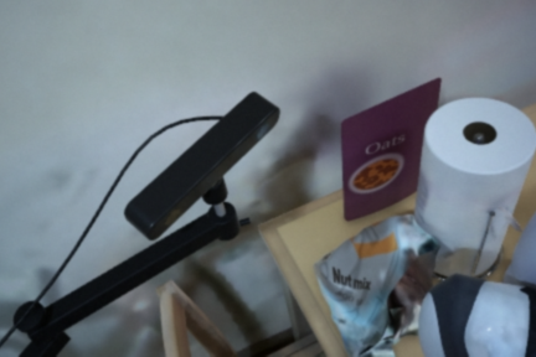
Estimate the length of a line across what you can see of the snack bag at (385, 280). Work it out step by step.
True size ≈ 18.2 cm
Edge pixels: (363, 229), (408, 334)
Size in pixels = sqrt((408 - 363)^2 + (334 - 229)^2) = 114 px
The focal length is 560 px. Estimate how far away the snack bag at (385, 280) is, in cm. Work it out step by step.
Depth = focal length * true size / size in pixels = 560 * 18.2 / 114 = 89.4 cm
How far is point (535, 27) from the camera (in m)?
1.079
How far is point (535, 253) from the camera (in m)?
0.518
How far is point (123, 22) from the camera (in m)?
0.768
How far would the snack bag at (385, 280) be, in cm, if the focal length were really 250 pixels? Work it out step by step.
Depth = focal length * true size / size in pixels = 250 * 18.2 / 114 = 39.9 cm
